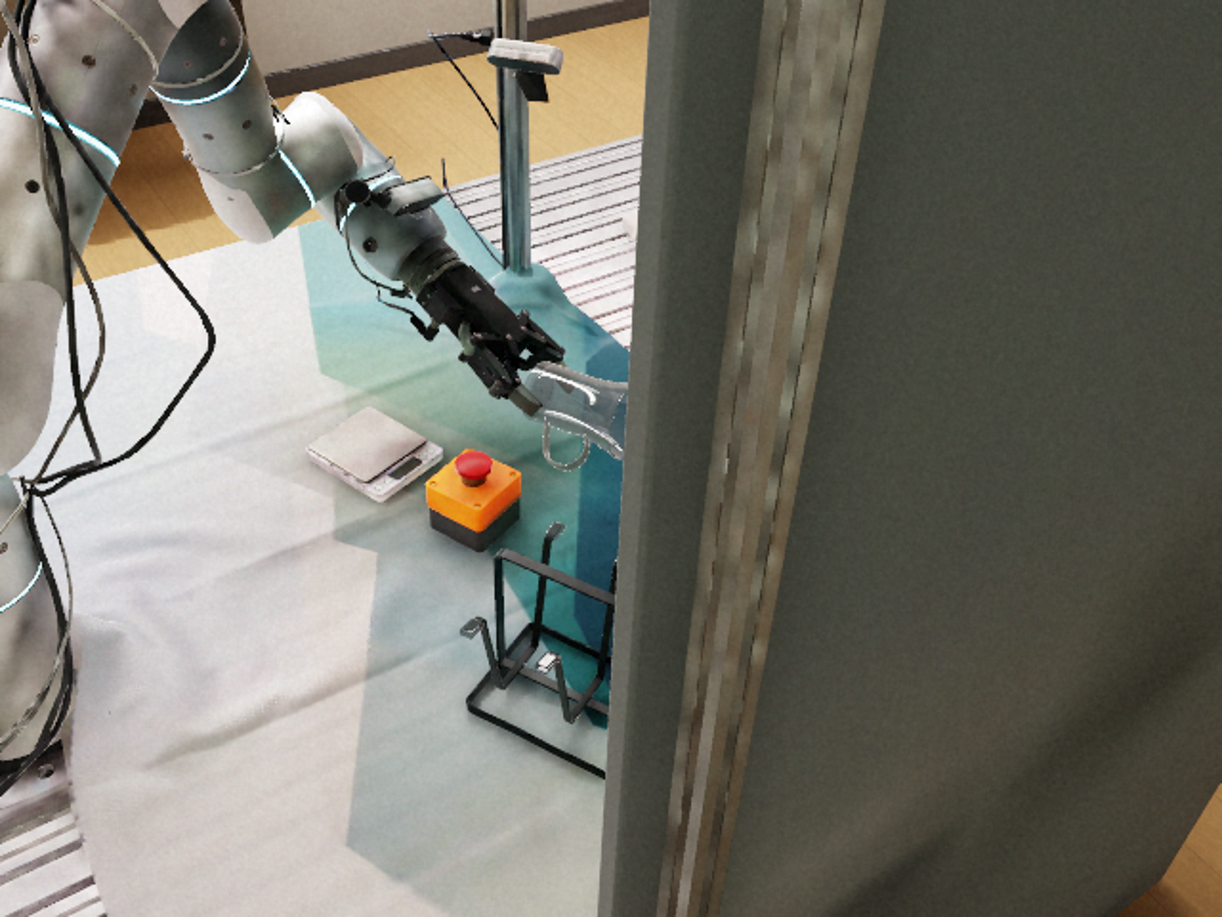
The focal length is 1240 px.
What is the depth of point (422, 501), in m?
1.401
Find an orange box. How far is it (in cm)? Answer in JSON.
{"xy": [493, 493], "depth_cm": 132.1}
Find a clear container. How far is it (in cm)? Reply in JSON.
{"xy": [562, 390], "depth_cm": 138.5}
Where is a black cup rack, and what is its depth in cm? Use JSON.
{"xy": [501, 661], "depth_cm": 121.3}
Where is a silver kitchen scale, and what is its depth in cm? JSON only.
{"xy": [379, 459], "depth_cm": 142.3}
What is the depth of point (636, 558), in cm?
59.7
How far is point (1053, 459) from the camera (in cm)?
80.1
